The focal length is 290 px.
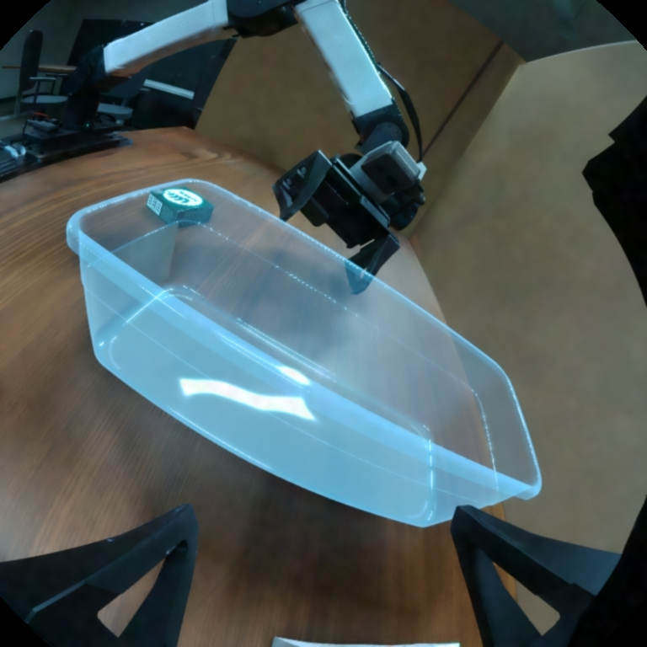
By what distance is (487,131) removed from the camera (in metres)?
0.610

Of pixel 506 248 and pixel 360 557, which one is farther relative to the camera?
pixel 506 248

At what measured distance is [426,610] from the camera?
0.418 ft

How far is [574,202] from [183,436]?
538 millimetres

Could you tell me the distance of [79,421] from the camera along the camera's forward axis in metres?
0.122

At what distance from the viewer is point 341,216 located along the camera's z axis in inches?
12.18

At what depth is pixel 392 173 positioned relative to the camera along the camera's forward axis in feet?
0.796

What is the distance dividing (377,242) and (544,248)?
0.272 meters

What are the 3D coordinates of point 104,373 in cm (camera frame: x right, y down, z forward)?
(-14.4, 3.3, 15.2)

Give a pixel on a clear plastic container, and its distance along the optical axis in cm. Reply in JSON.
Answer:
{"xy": [214, 273], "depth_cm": 23.3}

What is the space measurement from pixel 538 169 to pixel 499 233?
0.156 metres

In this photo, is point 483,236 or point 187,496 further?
point 483,236

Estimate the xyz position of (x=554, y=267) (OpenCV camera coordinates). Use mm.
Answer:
(321, -78, 310)

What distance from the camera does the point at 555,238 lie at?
1.049 ft

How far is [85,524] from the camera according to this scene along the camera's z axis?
0.087 metres

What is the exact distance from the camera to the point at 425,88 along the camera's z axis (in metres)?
0.612

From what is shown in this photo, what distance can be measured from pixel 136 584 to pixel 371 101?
0.461 meters

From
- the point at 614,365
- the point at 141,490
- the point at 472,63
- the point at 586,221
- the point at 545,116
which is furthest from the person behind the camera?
the point at 472,63
